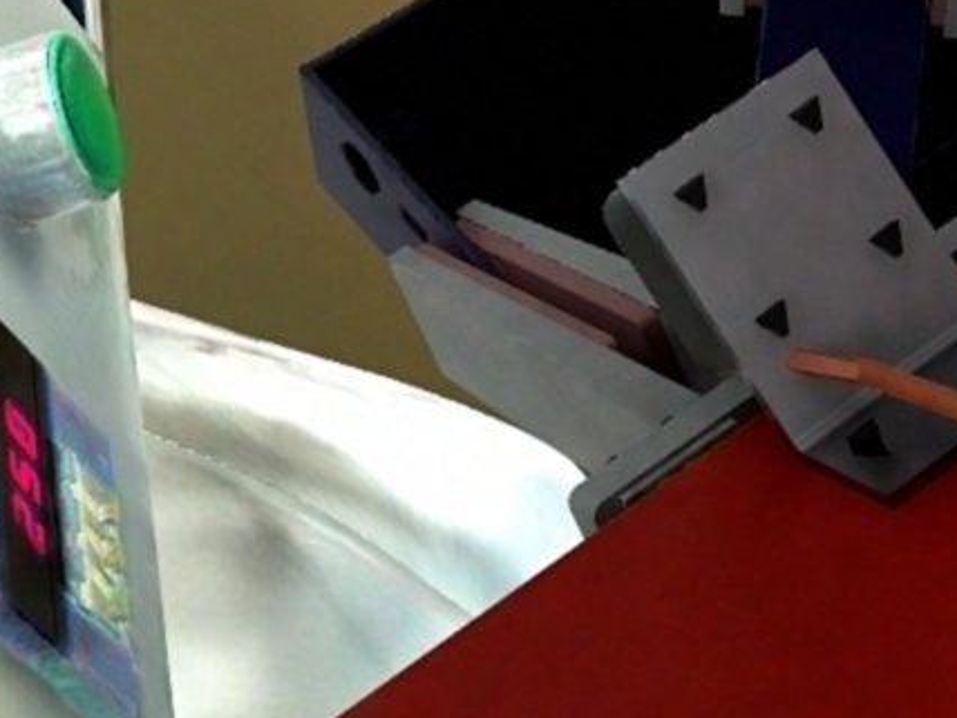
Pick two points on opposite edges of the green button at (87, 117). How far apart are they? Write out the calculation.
Real span: about 2.7 cm
Endpoints: (58, 31), (113, 194)
Span in the image = sqrt((113 - 58)^2 + (194 - 31)^2) = 172 px
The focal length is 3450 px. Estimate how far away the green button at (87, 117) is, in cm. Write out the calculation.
Distance from the camera = focal length * real span / span in the image = 3450 * 2.7 / 172 = 54.2 cm
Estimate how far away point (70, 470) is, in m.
0.513
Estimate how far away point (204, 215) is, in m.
0.963
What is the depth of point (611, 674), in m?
0.347
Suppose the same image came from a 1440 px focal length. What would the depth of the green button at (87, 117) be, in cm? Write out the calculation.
Distance from the camera = focal length * real span / span in the image = 1440 * 2.7 / 172 = 22.6 cm
